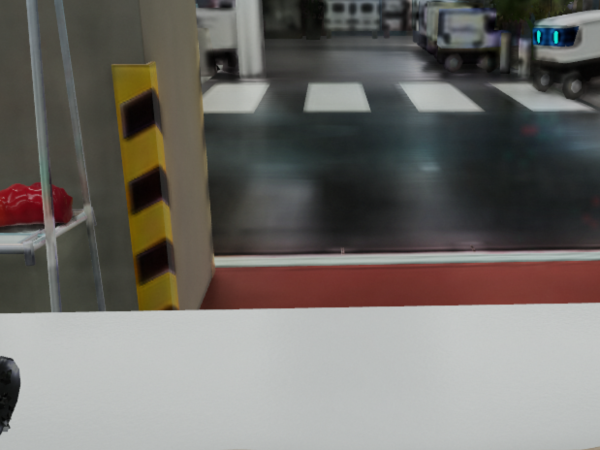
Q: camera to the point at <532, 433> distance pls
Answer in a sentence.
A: The camera sees the point at <532, 433> at a depth of 13.6 inches.
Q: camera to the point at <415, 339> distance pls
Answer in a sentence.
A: The camera sees the point at <415, 339> at a depth of 17.4 inches.
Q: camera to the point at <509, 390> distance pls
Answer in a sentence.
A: The camera sees the point at <509, 390> at a depth of 15.1 inches.
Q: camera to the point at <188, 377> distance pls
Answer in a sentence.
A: The camera sees the point at <188, 377> at a depth of 16.2 inches.
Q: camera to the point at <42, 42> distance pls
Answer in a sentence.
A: The camera sees the point at <42, 42> at a depth of 77.4 inches.
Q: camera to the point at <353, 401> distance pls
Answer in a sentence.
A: The camera sees the point at <353, 401> at a depth of 14.9 inches.
